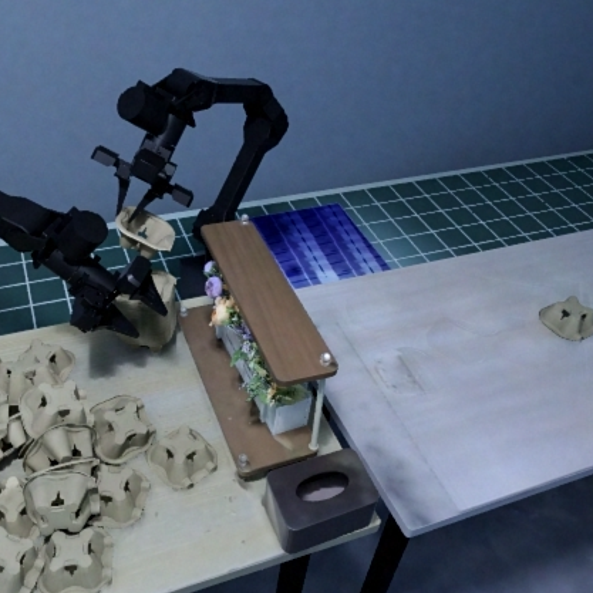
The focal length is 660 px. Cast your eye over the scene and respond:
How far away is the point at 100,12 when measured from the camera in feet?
5.57

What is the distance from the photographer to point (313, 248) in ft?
6.88

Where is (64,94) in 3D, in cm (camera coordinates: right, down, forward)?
(-64.5, -56.0, 179.7)

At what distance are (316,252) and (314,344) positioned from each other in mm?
1088

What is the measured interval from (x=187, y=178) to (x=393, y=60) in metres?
0.76

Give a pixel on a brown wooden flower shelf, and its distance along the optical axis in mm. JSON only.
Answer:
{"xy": [289, 344], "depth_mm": 1010}

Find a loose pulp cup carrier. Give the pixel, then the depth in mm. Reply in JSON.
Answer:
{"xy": [56, 585], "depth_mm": 914}

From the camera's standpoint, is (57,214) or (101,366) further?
(101,366)

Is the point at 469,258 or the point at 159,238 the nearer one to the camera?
the point at 159,238

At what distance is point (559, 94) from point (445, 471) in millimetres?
1885

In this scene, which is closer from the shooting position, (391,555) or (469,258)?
(391,555)

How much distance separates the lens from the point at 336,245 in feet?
6.97

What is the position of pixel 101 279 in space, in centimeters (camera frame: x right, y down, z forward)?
(-31.2, -2.7, 103.5)

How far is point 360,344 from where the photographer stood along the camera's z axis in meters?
1.37

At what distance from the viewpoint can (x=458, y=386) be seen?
4.314 feet

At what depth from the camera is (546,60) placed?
7.929ft

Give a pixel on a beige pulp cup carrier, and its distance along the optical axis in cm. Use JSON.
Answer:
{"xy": [148, 246], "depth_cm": 114.9}

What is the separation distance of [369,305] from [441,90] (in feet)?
3.83

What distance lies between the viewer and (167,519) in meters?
1.03

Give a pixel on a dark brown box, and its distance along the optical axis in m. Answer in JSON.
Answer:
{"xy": [323, 487], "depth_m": 1.106}

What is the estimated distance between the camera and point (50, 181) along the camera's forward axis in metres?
1.95
